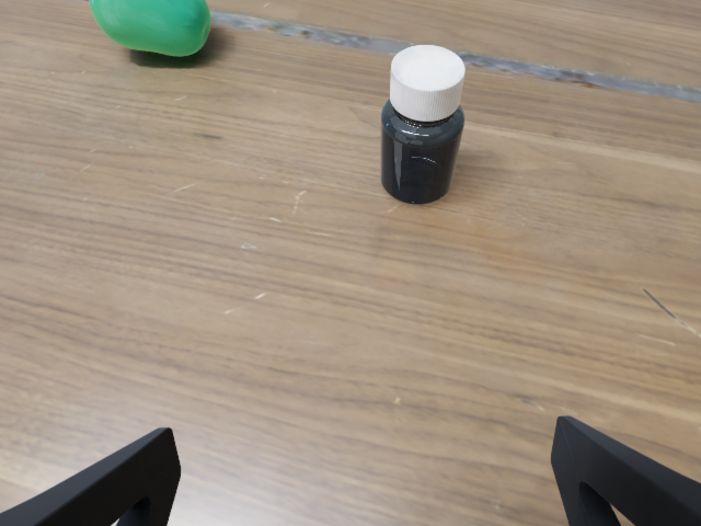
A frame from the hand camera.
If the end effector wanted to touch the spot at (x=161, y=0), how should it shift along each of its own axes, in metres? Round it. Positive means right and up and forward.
[-0.14, +0.13, +0.29]

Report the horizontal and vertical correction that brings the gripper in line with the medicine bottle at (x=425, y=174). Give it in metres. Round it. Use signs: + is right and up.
[+0.03, +0.03]

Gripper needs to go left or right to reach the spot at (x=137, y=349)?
left

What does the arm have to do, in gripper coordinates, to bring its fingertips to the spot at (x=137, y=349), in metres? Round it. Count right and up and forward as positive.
[-0.12, -0.05, +0.12]

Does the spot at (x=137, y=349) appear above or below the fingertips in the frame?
above

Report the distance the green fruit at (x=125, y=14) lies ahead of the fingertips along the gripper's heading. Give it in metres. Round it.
0.28

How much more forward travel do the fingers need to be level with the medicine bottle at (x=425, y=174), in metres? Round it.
0.18

